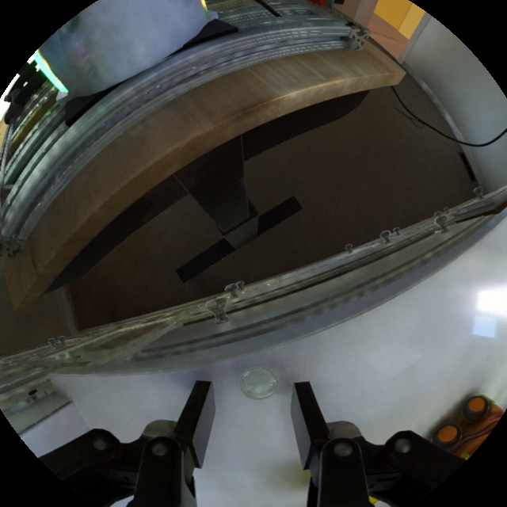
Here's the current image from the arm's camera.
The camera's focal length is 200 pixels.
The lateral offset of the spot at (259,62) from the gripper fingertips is 6 mm right.
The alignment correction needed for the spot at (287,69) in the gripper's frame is 33 mm right and 243 mm up.
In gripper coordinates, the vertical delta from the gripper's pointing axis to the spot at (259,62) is 250 mm up.
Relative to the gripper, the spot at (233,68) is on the left.
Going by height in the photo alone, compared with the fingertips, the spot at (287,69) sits higher.
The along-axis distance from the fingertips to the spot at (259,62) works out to 62 mm.
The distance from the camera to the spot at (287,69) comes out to 139 mm.
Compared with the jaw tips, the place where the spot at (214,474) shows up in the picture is lower.
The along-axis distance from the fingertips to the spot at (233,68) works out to 56 mm.
